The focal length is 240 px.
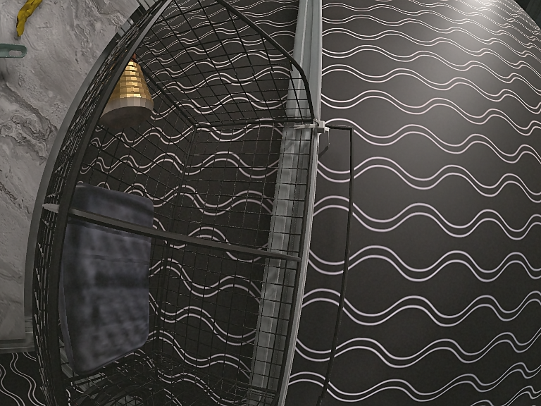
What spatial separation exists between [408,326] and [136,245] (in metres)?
0.227

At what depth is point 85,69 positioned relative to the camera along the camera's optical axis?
0.284 m

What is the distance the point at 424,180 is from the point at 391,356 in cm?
16.2

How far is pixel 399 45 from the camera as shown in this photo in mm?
226

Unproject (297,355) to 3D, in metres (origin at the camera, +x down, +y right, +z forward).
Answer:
(0.137, 0.024, 0.181)

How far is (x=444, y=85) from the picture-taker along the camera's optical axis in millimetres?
198

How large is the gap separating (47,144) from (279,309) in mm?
409

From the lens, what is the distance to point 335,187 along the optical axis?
208 mm

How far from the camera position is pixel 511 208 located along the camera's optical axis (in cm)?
15.0

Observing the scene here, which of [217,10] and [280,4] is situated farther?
[217,10]

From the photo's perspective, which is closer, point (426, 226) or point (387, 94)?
point (426, 226)

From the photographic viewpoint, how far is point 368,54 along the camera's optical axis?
0.767 feet

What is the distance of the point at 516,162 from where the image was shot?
155 millimetres

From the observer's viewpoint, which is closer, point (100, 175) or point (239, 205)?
point (239, 205)

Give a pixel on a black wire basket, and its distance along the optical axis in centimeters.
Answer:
(51, 294), 4.1 centimeters

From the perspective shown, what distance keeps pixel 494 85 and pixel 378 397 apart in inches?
14.99

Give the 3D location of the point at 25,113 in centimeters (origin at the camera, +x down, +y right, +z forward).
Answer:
(-13.3, -36.5, 19.6)

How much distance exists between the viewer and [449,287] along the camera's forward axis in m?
0.158
